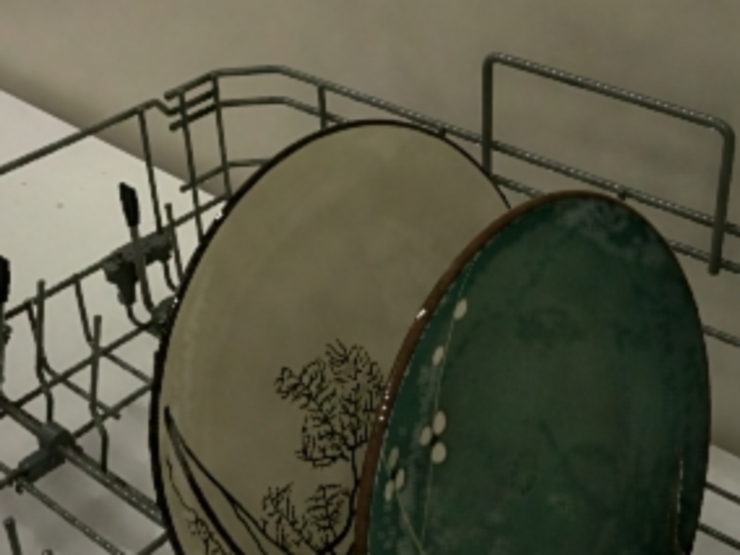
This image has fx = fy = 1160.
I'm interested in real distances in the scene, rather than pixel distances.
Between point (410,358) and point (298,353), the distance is 11cm.
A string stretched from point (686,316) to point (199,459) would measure 21cm.
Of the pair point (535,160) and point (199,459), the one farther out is point (535,160).
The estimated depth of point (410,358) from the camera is 36cm.
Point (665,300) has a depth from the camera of 47cm.
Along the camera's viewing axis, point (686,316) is 48cm out.
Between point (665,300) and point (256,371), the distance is 17cm.
